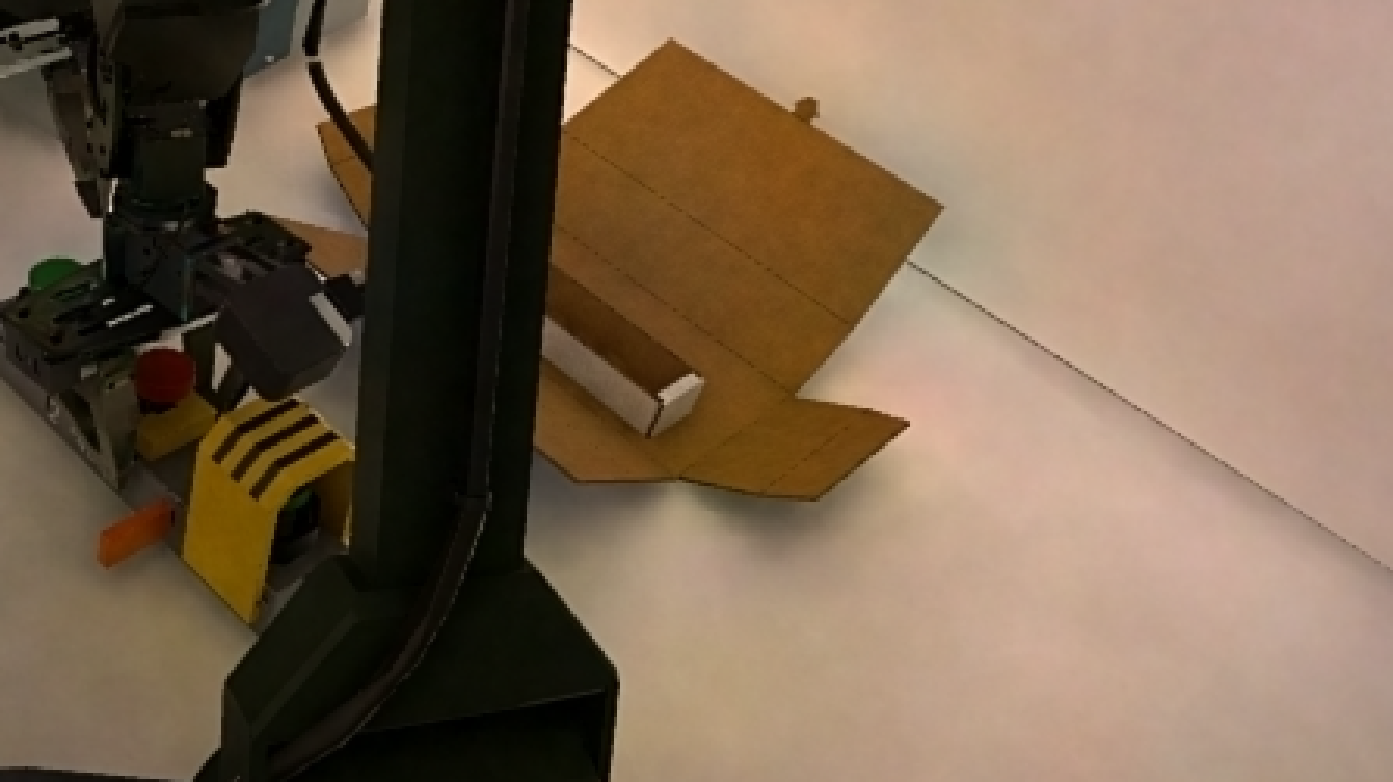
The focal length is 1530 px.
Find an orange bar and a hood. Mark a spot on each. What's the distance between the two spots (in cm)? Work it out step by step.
Orange bar: at (116, 537), depth ≈ 70.9 cm
Hood: at (253, 468), depth ≈ 67.4 cm
Difference in the image plane ≈ 7.8 cm
Depth difference = 70.9 − 67.4 = 3.5 cm
Distance = √(difference in the image plane² + depth difference²) = √(7.8² + 3.5²) = 8.5 cm
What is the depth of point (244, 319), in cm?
64.1
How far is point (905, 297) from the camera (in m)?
1.07
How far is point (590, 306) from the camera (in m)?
0.94
